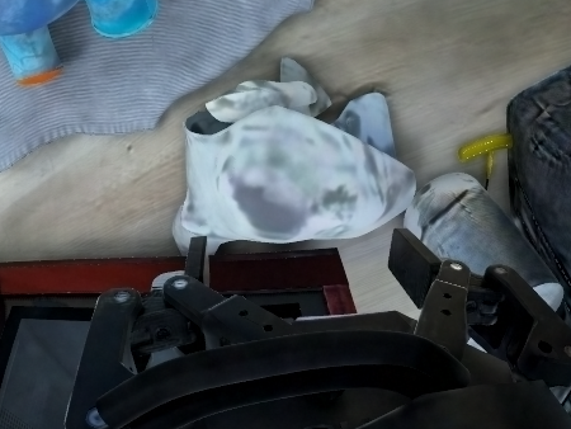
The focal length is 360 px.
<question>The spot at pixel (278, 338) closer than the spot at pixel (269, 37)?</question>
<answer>Yes</answer>
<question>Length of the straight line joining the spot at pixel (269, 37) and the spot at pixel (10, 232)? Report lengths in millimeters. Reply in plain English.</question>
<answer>Roughly 320 millimeters in a straight line.</answer>
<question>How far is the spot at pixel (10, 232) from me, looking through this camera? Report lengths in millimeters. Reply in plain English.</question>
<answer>Maybe 306 millimeters.</answer>
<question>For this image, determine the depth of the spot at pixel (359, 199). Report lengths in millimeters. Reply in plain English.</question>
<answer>Looks like 261 millimeters.</answer>
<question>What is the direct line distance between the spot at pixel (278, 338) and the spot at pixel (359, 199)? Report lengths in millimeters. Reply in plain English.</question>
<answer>Close to 225 millimeters.</answer>
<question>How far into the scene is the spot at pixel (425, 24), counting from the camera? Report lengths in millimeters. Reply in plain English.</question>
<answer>Estimated at 252 millimeters.</answer>
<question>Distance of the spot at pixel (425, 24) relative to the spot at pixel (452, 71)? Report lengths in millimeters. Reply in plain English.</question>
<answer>That's roughly 50 millimeters.</answer>
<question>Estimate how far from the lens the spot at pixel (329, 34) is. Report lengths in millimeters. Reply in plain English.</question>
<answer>250 millimeters or so.</answer>
